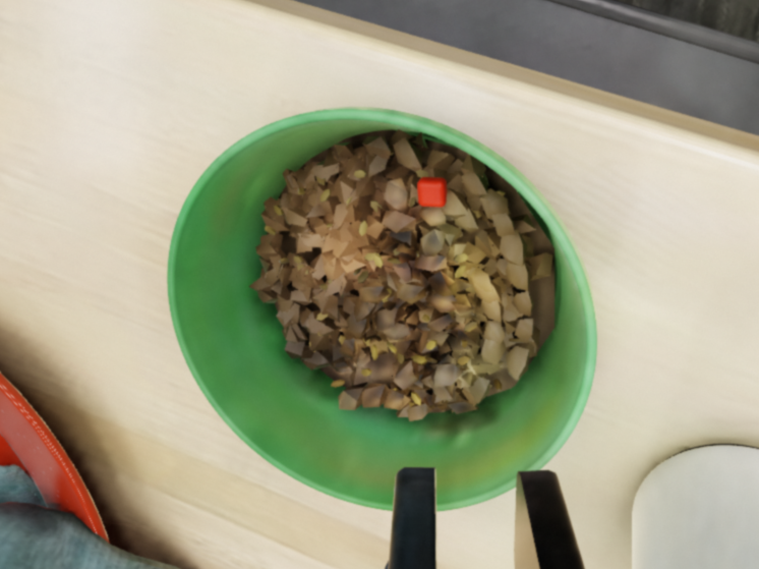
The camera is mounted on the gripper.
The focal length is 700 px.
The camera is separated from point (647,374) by 8.9 inches.
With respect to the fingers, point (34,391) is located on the left.
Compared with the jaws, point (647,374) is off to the right.
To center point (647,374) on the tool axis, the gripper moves 2.4 inches to the right and 1.2 inches down.
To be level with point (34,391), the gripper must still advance 6.5 inches.
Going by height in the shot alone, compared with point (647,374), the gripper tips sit lower.
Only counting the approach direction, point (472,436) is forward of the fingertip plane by 3.3 inches.
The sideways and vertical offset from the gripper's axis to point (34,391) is 7.0 inches to the left and 3.1 inches down.
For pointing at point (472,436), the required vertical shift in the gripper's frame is down.
